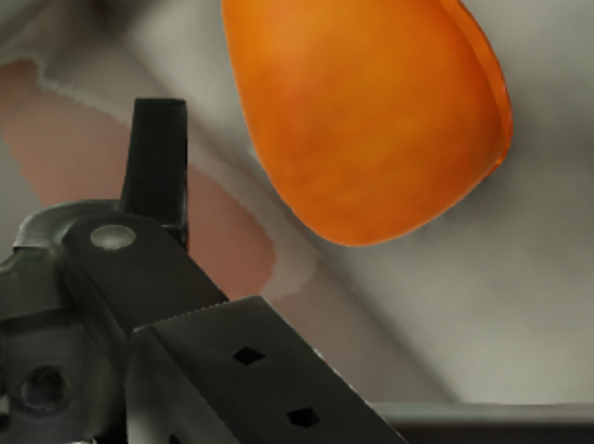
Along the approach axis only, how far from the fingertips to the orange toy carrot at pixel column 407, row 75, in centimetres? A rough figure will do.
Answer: about 3 centimetres
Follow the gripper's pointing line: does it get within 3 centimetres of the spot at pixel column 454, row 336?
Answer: no
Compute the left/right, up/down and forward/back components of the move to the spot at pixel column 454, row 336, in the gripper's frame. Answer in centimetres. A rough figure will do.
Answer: 2 centimetres to the right; 7 centimetres down; 4 centimetres forward
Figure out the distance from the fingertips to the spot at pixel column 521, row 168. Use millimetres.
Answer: about 55 millimetres
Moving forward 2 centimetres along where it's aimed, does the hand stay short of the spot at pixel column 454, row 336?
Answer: yes
